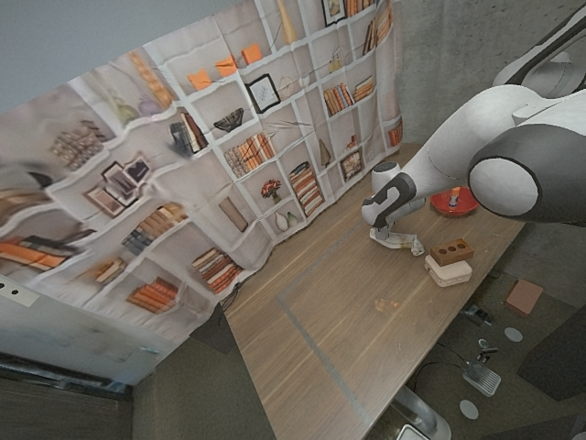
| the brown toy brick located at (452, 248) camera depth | 66 cm |
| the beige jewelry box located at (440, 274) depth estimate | 64 cm |
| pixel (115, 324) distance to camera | 148 cm |
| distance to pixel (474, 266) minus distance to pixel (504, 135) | 46 cm |
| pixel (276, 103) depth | 77 cm |
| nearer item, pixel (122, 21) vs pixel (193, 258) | pixel (193, 258) |
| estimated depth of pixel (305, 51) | 75 cm |
